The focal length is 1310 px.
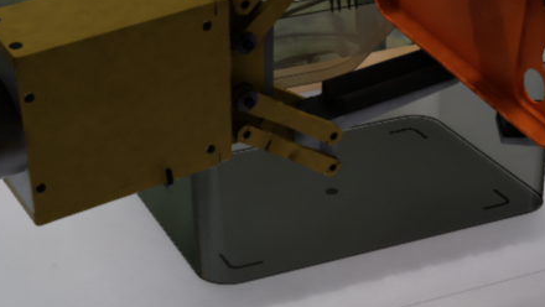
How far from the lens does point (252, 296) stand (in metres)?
0.718

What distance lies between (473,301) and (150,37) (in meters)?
0.270

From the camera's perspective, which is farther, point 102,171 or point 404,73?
point 404,73

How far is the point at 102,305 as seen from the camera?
716mm

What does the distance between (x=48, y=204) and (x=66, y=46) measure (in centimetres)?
7.3

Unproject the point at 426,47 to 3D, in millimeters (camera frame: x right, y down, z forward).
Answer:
(77, -53, 652)

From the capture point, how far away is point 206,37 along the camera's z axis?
0.540m

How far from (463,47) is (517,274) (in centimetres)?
15.7

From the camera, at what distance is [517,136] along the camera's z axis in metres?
0.623

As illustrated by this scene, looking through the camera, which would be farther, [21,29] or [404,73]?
[404,73]

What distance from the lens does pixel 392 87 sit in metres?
0.628

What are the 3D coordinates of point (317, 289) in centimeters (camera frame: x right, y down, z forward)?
(2.5, 7.5, 72.3)

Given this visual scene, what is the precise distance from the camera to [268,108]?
0.585 metres

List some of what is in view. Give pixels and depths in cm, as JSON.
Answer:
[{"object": "orange phone case", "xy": [460, 15], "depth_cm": 63.2}]

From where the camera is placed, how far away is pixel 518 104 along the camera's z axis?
0.610m

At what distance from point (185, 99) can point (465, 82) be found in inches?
5.89

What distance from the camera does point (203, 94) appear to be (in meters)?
0.555
